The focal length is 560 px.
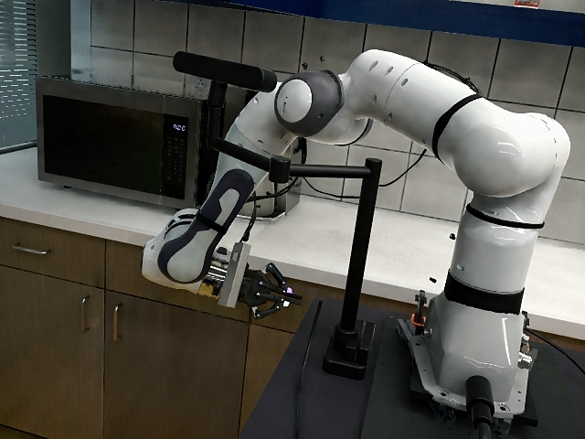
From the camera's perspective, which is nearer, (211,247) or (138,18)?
(211,247)

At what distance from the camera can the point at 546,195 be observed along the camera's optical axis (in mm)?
803

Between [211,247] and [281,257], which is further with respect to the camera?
[281,257]

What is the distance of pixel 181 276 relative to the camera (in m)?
1.047

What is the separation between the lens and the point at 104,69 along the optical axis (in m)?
2.016

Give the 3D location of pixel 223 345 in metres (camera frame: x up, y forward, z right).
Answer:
(-0.338, 1.499, -0.185)

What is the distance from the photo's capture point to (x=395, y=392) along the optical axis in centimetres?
82.5

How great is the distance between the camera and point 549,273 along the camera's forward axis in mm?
1491

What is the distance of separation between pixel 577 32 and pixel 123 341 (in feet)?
4.648

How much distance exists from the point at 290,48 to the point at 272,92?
0.911m

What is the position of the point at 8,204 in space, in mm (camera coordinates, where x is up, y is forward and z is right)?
(41, 1521, -774)

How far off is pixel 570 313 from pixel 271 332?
712 mm

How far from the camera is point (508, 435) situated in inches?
29.83

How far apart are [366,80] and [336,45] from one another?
3.214 ft

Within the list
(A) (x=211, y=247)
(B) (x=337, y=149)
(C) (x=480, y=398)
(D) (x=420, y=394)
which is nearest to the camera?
(C) (x=480, y=398)

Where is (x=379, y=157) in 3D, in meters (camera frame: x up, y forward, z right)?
(0.205, 1.854, 0.290)

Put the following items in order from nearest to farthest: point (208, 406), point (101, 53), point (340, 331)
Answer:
1. point (340, 331)
2. point (208, 406)
3. point (101, 53)

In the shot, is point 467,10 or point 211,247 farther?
point 467,10

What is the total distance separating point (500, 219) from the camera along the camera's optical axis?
0.798m

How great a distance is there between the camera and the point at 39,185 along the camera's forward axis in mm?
1718

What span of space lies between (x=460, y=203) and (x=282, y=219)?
1.967 feet

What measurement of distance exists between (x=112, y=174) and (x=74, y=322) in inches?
17.35

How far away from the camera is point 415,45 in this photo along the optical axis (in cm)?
173.1
